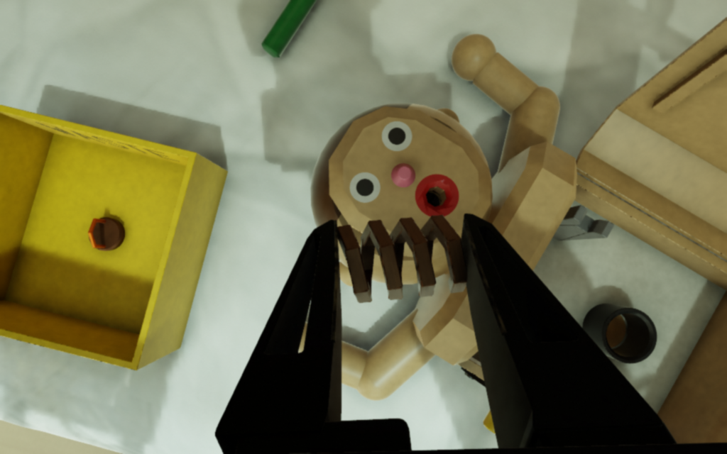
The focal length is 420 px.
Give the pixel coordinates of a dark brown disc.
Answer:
(111, 233)

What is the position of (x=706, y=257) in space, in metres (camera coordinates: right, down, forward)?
(0.199, 0.018, 0.244)

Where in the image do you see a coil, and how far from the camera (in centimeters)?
[407,226], 11.7 centimeters

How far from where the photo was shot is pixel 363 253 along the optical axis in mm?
127

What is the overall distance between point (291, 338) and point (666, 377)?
0.903 feet

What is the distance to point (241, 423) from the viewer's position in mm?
64

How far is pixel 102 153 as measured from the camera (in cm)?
29.4

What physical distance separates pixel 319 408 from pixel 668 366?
0.940 feet

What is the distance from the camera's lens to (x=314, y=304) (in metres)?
0.088

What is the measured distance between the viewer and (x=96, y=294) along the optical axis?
0.288m

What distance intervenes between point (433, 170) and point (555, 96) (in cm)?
13.7

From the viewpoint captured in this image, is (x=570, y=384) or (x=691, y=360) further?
(x=691, y=360)

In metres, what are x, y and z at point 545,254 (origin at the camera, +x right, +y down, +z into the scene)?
(0.116, 0.017, 0.268)

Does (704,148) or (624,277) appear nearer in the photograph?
(704,148)

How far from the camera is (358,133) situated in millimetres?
194

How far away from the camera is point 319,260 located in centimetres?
10.3

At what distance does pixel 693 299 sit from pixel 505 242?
23.9 cm

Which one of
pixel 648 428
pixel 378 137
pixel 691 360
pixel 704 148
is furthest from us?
pixel 691 360

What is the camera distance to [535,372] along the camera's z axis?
0.229ft
